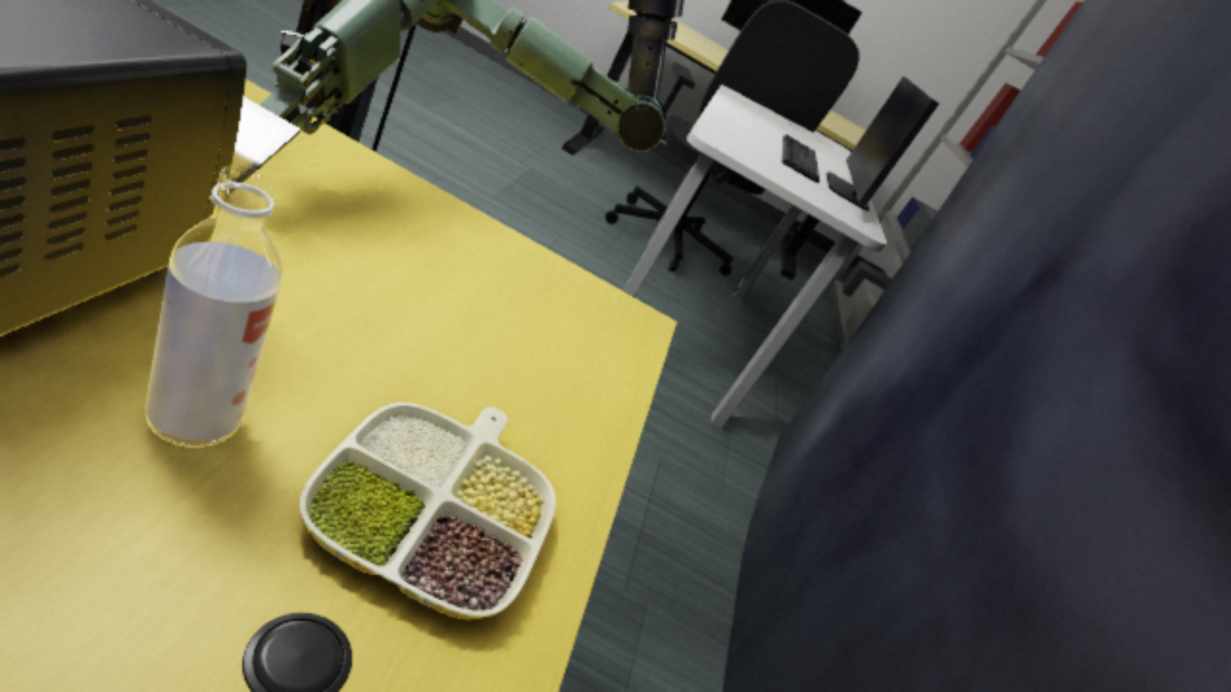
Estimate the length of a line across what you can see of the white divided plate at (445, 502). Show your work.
Actual size: about 16.2 cm
Opposite edges: (342, 443), (540, 549)
Size in pixels = sqrt((540 - 342)^2 + (549 - 443)^2) = 225 px
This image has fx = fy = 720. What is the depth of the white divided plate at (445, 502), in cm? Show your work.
Distance from the camera = focal length * actual size / size in pixels = 720 * 16.2 / 225 = 51.8 cm
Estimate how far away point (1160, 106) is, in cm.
114.1
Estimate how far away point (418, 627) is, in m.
0.456
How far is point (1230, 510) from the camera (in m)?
0.663
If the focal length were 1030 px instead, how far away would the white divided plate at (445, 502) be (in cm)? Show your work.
Distance from the camera = focal length * actual size / size in pixels = 1030 * 16.2 / 225 = 74.2 cm
